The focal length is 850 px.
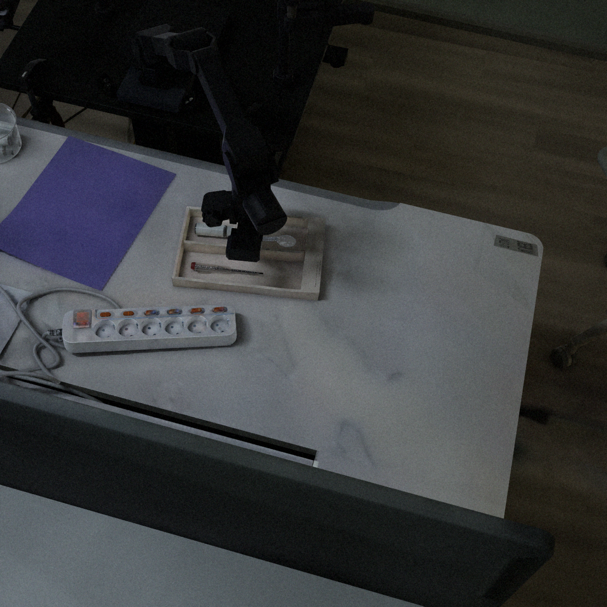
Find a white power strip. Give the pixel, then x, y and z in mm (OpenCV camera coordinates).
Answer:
(199, 319), at (-192, 30, 1573)

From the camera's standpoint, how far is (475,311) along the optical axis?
1.642 m

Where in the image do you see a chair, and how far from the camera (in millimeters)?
[562, 353], 2366 millimeters

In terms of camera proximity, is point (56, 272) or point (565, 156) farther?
point (565, 156)

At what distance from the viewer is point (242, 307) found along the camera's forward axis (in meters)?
1.625

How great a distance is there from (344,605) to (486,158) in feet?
6.060

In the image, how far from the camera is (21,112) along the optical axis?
2841 mm

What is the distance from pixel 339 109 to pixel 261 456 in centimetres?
205.8

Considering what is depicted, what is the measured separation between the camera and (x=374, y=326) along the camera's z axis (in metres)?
1.615

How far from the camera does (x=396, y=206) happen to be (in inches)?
69.86

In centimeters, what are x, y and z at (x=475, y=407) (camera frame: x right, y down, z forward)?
(31.0, 18.8, 153.3)

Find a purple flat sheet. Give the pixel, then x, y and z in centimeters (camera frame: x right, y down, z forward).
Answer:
(90,220), at (-43.0, -16.7, 171.7)

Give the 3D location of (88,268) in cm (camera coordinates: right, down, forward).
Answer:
(-41.8, -6.8, 165.5)

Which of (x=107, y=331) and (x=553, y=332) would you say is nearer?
(x=107, y=331)

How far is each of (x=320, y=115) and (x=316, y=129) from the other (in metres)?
0.064

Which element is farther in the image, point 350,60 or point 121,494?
point 350,60

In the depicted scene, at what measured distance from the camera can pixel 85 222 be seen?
1.715 metres

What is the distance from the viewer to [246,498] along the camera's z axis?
3.739 feet

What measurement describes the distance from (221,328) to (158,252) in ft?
0.757

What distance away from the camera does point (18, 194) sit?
1.747 metres
